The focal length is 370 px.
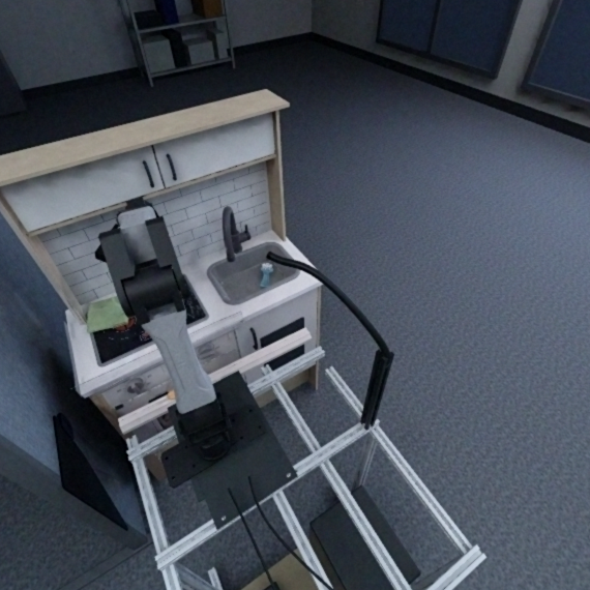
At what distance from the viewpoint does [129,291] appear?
1.657ft

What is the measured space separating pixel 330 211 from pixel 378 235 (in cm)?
35.5

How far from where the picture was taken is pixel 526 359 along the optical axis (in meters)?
1.606

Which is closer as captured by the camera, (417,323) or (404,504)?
(404,504)

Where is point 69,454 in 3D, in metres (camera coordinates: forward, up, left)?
(0.855, -0.352, 0.504)

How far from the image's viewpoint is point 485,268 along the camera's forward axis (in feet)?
6.433

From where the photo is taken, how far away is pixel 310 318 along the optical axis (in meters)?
1.160

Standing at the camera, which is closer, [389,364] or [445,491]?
[389,364]

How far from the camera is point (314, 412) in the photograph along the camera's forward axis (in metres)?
1.475

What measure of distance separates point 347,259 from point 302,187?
75.8 centimetres

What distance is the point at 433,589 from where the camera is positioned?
61.2 centimetres

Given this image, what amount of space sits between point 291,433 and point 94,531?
69.5 cm

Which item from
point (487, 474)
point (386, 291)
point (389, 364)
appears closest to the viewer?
point (389, 364)

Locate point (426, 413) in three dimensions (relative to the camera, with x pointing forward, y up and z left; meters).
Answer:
(1.464, -0.437, -0.497)

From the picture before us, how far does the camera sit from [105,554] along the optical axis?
1.195m

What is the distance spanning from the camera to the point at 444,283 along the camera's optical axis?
6.237 feet

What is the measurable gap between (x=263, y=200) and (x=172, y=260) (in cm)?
64.0
